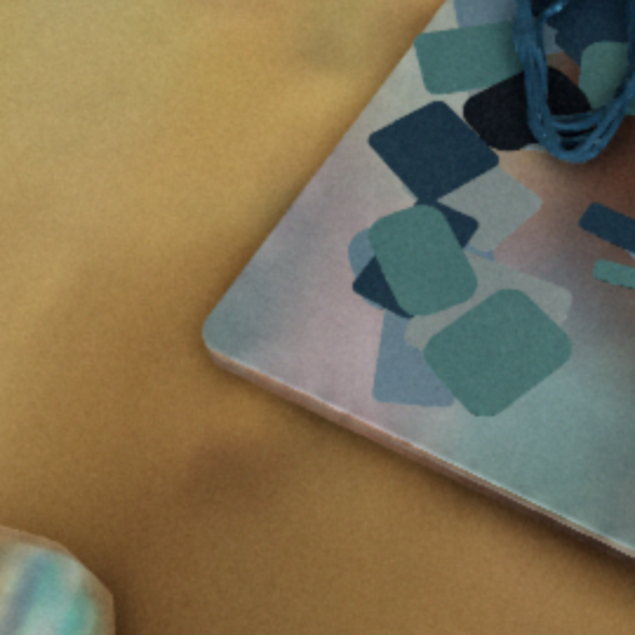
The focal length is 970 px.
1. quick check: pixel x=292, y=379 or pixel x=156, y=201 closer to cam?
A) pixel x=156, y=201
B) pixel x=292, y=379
B
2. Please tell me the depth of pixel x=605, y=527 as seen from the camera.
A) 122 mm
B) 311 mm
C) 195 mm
B
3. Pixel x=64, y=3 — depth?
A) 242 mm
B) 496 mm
B
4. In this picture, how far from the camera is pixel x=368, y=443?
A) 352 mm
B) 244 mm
A
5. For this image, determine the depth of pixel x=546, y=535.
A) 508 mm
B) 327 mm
B
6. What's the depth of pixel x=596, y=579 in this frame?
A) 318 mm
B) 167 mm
A
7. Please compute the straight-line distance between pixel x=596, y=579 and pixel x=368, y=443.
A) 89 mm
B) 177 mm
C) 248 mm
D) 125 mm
A
